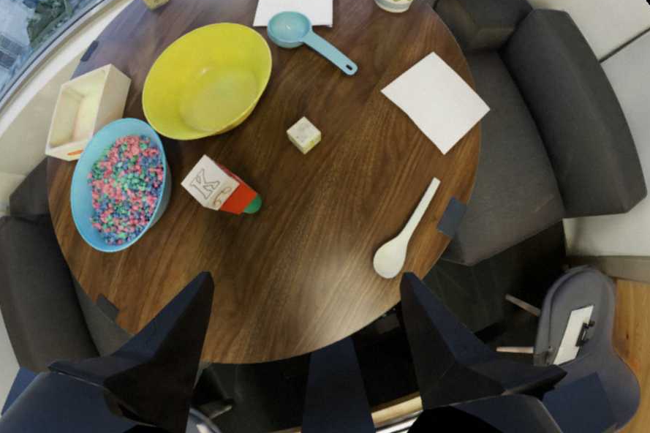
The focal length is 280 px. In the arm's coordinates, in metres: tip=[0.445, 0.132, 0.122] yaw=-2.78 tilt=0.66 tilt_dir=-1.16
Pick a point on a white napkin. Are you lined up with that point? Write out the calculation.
White napkin: pixel (429, 105)
Where the gripper would land if it went straight down: (318, 255)
Error right in the picture ≈ 0.153 m
Error up in the picture ≈ 0.203 m
Picture right, in the arm's axes = (cos(yaw), sin(yaw)) = (cos(-2.78), sin(-2.78)) = (-0.935, -0.354)
Picture up, in the arm's axes = (-sin(yaw), cos(yaw)) = (0.354, -0.935)
Move = error right × picture right + error up × picture up = 0.153 × (-0.935, -0.354) + 0.203 × (0.354, -0.935) = (-0.071, -0.244) m
Target = tip + move = (0.445, 0.132) + (-0.071, -0.244) = (0.374, -0.112) m
Length of the move = √((-0.071)² + (-0.244)²) = 0.254 m
Lined up (within 0.02 m)? 0.254 ≥ 0.02, so no
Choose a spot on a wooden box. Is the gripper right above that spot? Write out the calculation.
Wooden box: pixel (102, 106)
Where the gripper would land if it went straight down: (318, 255)
Error right in the picture ≈ -0.314 m
Error up in the picture ≈ 0.216 m
Picture right, in the arm's axes = (cos(yaw), sin(yaw)) = (cos(-2.78), sin(-2.78)) = (-0.935, -0.354)
Picture up, in the arm's axes = (-sin(yaw), cos(yaw)) = (0.354, -0.935)
Move = error right × picture right + error up × picture up = -0.314 × (-0.935, -0.354) + 0.216 × (0.354, -0.935) = (0.370, -0.091) m
Target = tip + move = (0.445, 0.132) + (0.370, -0.091) = (0.815, 0.041) m
Length of the move = √(0.370² + (-0.091)²) = 0.381 m
Lined up (within 0.02 m)? 0.381 ≥ 0.02, so no
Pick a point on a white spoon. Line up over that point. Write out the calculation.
White spoon: pixel (384, 266)
Where the gripper would land if it went straight down: (318, 255)
Error right in the picture ≈ 0.083 m
Error up in the picture ≈ -0.013 m
Picture right, in the arm's axes = (cos(yaw), sin(yaw)) = (cos(-2.78), sin(-2.78)) = (-0.935, -0.354)
Picture up, in the arm's axes = (-sin(yaw), cos(yaw)) = (0.354, -0.935)
Move = error right × picture right + error up × picture up = 0.083 × (-0.935, -0.354) + (-0.013) × (0.354, -0.935) = (-0.082, -0.017) m
Target = tip + move = (0.445, 0.132) + (-0.082, -0.017) = (0.363, 0.115) m
Length of the move = √((-0.082)² + (-0.017)²) = 0.084 m
Lined up before moving (within 0.02 m)? 0.084 ≥ 0.02, so no
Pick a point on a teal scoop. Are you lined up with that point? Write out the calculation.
Teal scoop: pixel (295, 31)
Where the gripper would land if it went straight down: (318, 255)
Error right in the picture ≈ -0.033 m
Error up in the picture ≈ 0.327 m
Picture right, in the arm's axes = (cos(yaw), sin(yaw)) = (cos(-2.78), sin(-2.78)) = (-0.935, -0.354)
Picture up, in the arm's axes = (-sin(yaw), cos(yaw)) = (0.354, -0.935)
Move = error right × picture right + error up × picture up = -0.033 × (-0.935, -0.354) + 0.327 × (0.354, -0.935) = (0.147, -0.294) m
Target = tip + move = (0.445, 0.132) + (0.147, -0.294) = (0.592, -0.162) m
Length of the move = √(0.147² + (-0.294)²) = 0.329 m
Lined up (within 0.02 m)? 0.329 ≥ 0.02, so no
